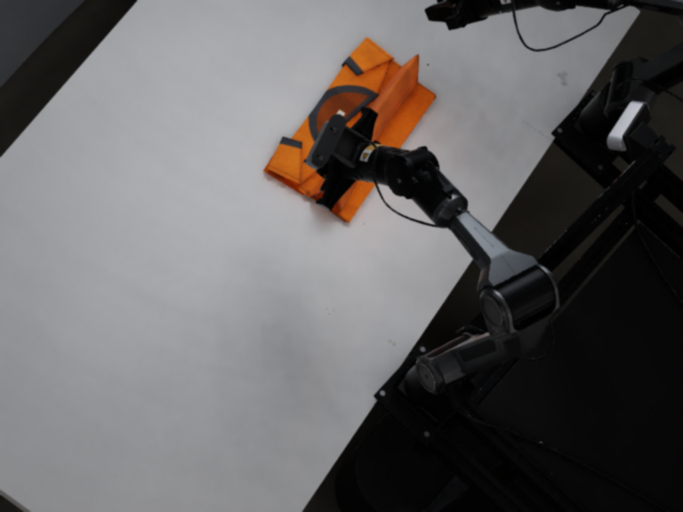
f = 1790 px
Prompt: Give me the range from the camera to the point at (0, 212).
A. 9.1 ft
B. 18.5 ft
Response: A

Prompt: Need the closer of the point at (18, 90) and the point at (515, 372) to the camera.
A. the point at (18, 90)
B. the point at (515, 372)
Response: B

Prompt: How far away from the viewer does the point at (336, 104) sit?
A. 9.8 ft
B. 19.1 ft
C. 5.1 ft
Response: A

